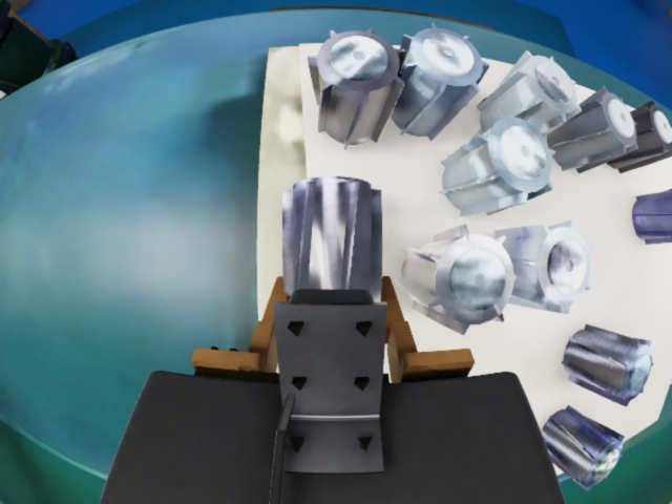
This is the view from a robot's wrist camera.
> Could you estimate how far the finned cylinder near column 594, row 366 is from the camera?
about 151 mm
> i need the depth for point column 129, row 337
about 199 mm
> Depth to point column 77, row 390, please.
about 197 mm
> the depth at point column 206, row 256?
about 202 mm
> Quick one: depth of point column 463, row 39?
about 126 mm
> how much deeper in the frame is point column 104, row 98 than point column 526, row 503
about 155 mm
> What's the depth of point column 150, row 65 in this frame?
about 207 mm
